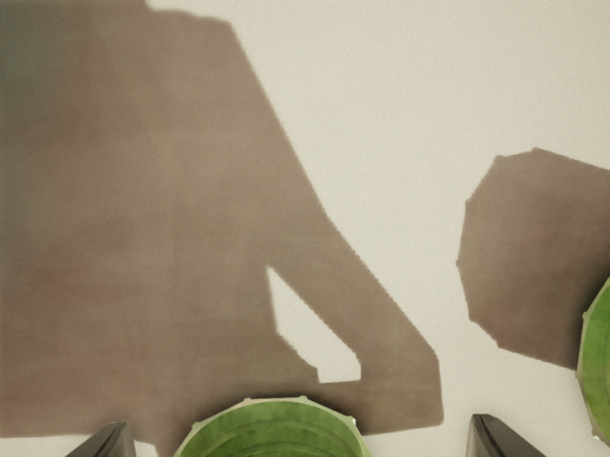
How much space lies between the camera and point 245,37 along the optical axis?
0.307 feet

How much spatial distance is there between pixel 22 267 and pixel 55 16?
0.041 meters

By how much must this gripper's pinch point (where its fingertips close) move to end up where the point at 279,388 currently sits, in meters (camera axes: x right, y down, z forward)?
(-0.003, -0.008, 0.011)

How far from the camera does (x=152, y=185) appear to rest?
0.100 m

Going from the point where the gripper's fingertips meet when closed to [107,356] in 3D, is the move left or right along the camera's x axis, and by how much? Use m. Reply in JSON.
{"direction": "left", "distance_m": 0.033}

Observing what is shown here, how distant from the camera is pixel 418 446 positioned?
0.110 m

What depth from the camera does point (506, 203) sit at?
9.9 cm

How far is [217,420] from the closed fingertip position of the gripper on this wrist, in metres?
0.014

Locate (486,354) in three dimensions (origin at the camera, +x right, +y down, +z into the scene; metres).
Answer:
(0.031, 0.022, 0.105)

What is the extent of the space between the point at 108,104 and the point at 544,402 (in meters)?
0.088

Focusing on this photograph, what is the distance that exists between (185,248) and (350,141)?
32 mm

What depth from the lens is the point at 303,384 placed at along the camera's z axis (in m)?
0.108

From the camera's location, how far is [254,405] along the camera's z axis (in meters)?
0.104

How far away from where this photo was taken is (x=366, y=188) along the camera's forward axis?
0.099m

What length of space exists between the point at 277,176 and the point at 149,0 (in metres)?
0.033

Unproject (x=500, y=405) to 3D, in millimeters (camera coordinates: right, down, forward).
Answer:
(34, 31, 107)

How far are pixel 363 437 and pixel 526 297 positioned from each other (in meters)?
0.038

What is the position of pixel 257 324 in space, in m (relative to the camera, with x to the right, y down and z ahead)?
(-0.008, 0.016, 0.105)

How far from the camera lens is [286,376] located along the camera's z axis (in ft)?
0.352

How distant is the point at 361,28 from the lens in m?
0.093

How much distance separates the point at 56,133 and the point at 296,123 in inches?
1.51
